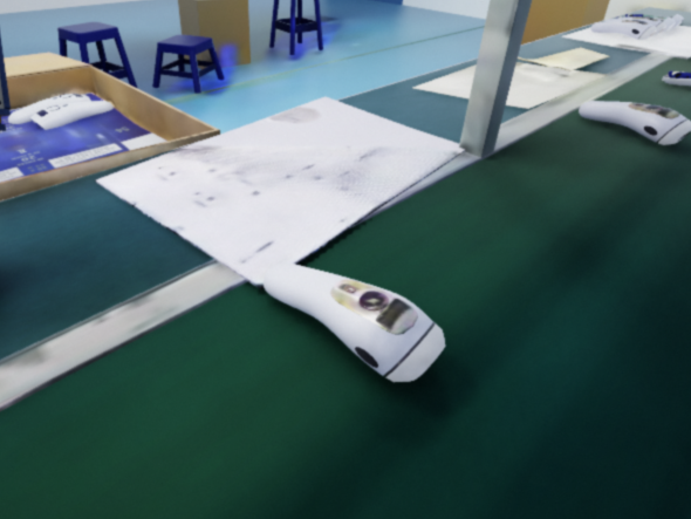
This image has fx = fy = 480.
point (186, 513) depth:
33 cm
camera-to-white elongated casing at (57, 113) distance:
94 cm
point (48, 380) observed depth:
40 cm
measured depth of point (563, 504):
37 cm
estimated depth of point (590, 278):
56 cm
